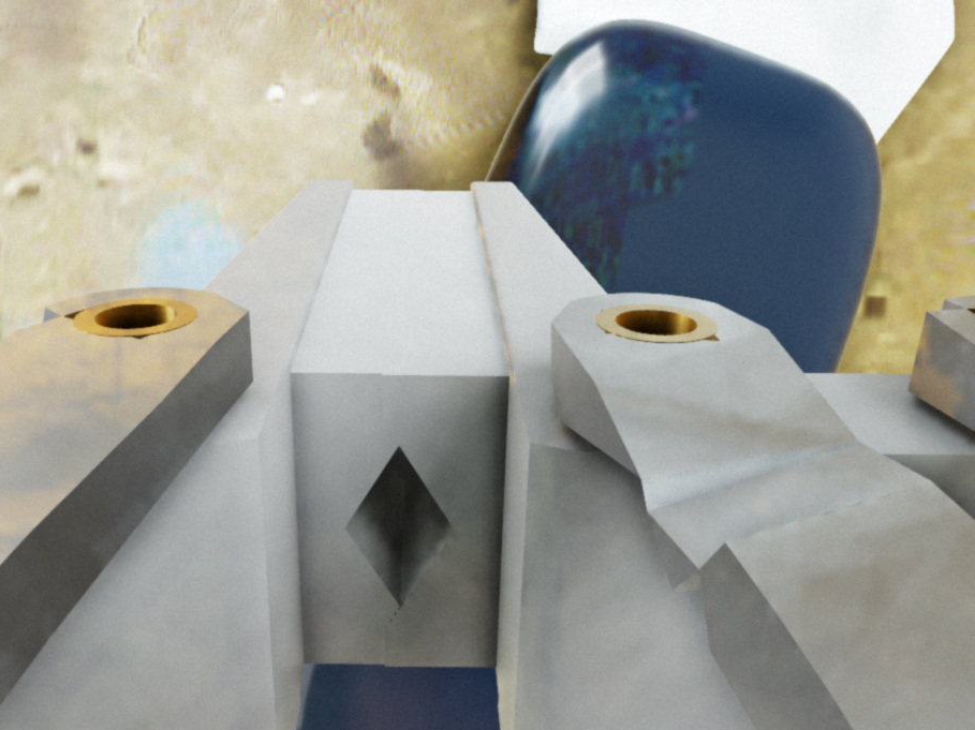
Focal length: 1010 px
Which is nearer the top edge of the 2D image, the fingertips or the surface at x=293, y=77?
The surface at x=293, y=77 is nearer the top of the 2D image than the fingertips.

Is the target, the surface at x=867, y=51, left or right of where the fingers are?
Right for the surface at x=867, y=51.

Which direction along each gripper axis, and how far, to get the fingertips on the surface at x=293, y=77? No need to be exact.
Approximately 2 cm left, 2 cm up and 8 cm forward.

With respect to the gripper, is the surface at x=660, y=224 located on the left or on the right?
That's right.

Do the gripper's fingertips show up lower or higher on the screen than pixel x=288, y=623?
In the shot, the gripper's fingertips appear higher than pixel x=288, y=623.

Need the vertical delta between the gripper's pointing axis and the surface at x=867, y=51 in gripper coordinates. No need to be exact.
Approximately 2 cm up.

